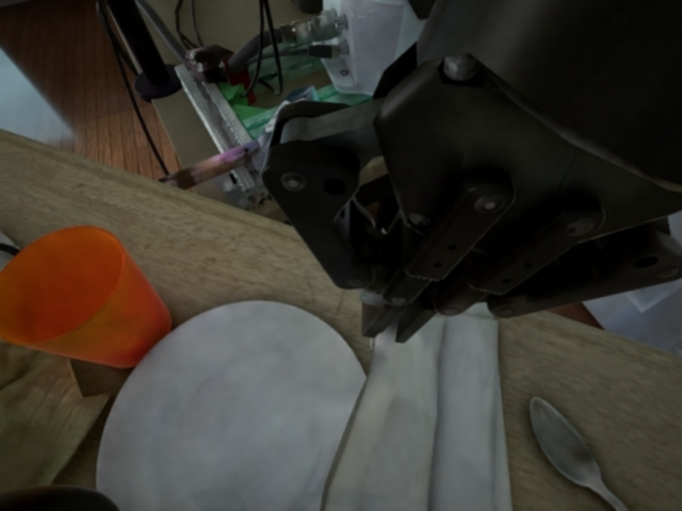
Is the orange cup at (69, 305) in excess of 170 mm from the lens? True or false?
true
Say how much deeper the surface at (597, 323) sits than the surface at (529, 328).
about 932 mm
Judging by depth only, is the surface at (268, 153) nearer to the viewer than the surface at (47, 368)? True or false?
true
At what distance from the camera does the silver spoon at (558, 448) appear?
about 230 mm
